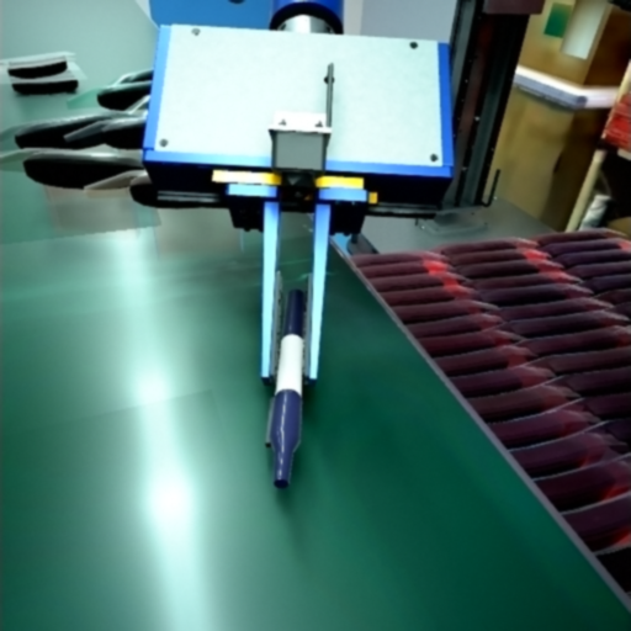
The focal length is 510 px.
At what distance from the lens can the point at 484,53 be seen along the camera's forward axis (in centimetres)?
113.3

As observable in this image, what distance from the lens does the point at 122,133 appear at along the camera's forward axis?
0.429 meters

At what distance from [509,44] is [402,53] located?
3.428 feet

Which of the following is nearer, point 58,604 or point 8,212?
point 58,604

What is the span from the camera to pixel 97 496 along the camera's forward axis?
0.723ft

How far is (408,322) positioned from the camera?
1.369ft

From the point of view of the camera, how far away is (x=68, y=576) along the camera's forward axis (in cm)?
19.3

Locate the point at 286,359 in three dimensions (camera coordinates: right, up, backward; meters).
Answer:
(-0.014, -0.022, -0.251)

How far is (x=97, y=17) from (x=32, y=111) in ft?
2.870

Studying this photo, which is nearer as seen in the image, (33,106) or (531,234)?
(33,106)

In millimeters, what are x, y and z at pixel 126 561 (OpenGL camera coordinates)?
(-74, -96, -198)

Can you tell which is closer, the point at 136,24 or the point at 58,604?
the point at 58,604

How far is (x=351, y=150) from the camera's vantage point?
25.2 centimetres

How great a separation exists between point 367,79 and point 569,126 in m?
1.596

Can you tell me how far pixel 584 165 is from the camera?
1697mm

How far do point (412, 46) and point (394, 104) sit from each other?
0.126ft

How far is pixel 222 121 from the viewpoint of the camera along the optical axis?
253 millimetres

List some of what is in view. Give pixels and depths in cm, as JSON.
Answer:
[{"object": "dark marker pen", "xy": [289, 433], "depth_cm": 21.2}]
